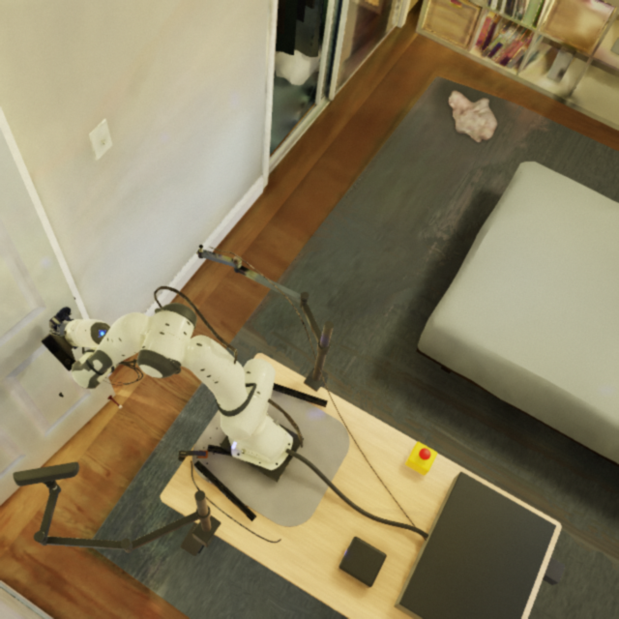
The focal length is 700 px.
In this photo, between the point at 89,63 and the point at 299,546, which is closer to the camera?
the point at 89,63

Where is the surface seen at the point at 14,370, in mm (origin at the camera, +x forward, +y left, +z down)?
(2437, 1018, 212)

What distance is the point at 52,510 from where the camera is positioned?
2.006m

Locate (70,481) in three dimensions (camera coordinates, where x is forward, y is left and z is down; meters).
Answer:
(3.071, 1.043, 0.748)

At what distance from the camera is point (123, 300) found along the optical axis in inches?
120.09

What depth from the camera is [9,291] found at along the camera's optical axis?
2.119m

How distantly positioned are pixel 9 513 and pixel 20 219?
1589 millimetres

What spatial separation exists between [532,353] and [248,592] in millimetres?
1540

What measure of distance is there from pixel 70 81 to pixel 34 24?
243 mm

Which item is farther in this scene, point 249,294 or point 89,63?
point 249,294

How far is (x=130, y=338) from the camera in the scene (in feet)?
6.327

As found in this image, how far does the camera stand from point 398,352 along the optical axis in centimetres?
348.7

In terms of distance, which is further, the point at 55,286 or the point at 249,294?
the point at 249,294

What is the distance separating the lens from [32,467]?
9.884 ft

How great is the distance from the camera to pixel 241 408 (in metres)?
2.017

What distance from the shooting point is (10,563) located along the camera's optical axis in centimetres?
289.7

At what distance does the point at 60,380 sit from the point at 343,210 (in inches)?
71.42
